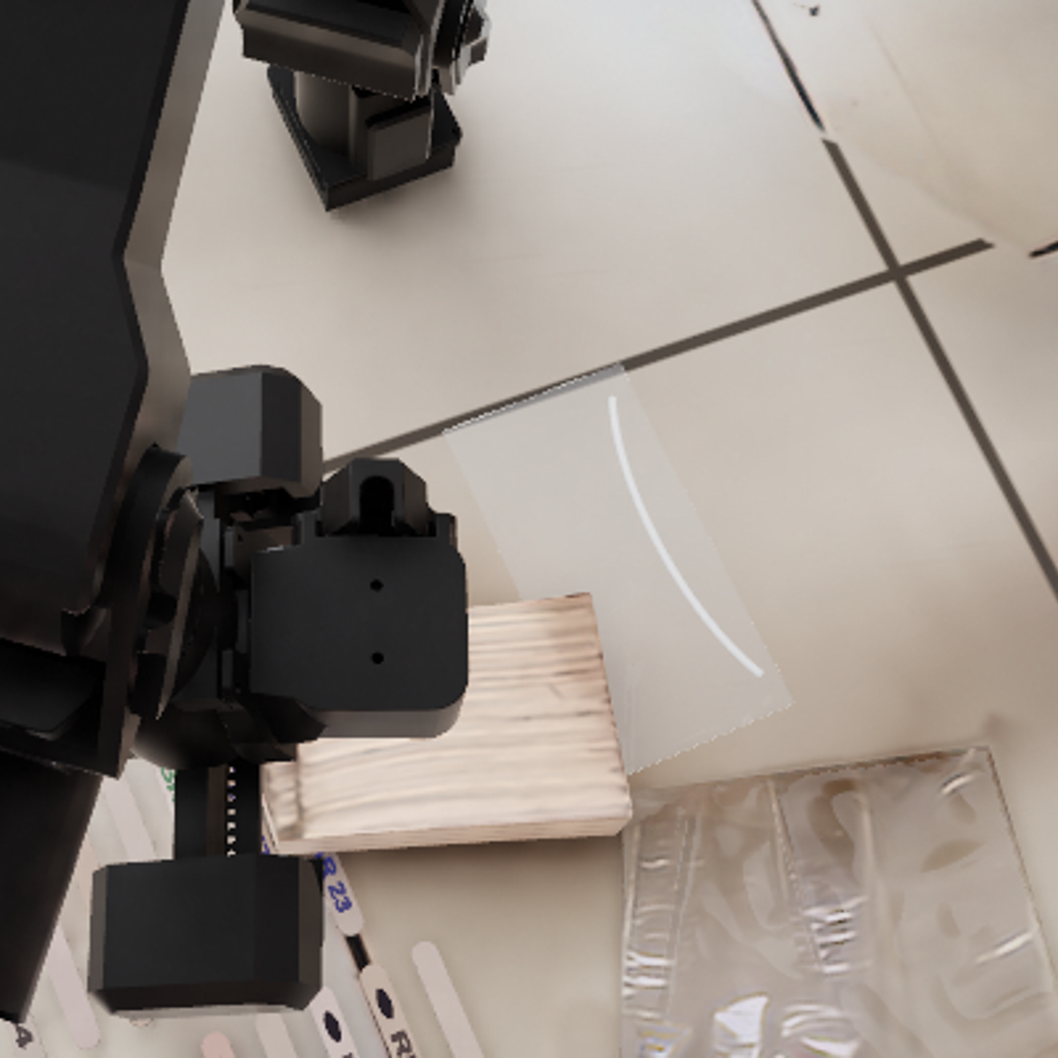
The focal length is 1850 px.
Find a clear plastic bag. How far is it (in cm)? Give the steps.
Position in the image: (585, 472)
Edge pixels: (529, 398), (705, 743)
Span in pixels = sqrt((705 - 529)^2 + (743 - 398)^2) = 387 px
True span: about 15.6 cm
Distance = focal length * true span / span in pixels = 1850 * 15.6 / 387 = 74.6 cm
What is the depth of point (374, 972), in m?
0.675
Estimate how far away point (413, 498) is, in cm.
49.6
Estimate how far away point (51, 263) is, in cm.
35.6
